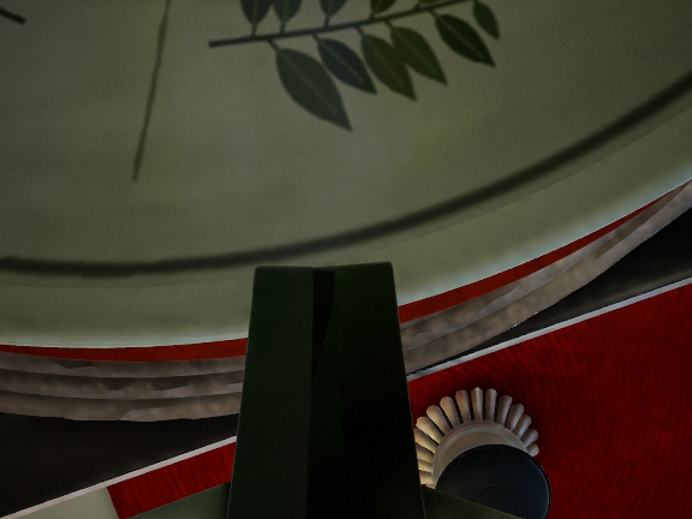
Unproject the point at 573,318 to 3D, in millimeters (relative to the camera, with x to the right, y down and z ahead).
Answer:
(55, 14, 250)

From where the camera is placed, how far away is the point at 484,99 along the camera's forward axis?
0.17 meters

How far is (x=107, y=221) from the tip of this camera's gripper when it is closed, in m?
0.09

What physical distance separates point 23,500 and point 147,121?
12.1cm

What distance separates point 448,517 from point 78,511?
22.00 inches

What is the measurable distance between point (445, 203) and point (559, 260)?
0.07m

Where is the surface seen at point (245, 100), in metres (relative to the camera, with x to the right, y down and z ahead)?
(-0.018, -0.029, 0.183)

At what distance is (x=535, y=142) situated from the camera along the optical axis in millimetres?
163

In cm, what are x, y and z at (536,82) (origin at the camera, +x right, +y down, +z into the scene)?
(3.2, -3.0, 17.2)

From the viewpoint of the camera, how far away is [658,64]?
162 mm

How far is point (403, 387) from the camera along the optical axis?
0.225 feet

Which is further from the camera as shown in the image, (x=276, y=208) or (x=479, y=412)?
(x=479, y=412)

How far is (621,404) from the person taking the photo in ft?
1.90

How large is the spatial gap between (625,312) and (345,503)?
1.729 ft

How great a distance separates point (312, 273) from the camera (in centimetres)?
8.1

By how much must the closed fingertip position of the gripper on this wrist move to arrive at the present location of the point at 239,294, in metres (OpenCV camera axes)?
(-0.014, -0.003, 0.064)

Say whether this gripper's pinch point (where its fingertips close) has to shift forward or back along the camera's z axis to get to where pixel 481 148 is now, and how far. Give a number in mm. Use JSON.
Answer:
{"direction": "forward", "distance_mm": 79}

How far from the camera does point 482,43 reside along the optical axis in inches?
7.07

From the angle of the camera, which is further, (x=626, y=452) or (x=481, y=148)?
(x=626, y=452)

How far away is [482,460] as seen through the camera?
0.50 meters

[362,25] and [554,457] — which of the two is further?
[554,457]

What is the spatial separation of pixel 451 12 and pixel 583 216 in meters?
0.05

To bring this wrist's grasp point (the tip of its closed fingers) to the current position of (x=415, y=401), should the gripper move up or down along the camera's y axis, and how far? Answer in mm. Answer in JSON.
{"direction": "down", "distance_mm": 71}

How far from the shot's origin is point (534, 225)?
0.15m

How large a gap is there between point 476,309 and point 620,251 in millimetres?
34

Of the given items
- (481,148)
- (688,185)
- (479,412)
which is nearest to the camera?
(481,148)

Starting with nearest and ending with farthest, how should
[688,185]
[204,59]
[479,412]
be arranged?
1. [204,59]
2. [688,185]
3. [479,412]
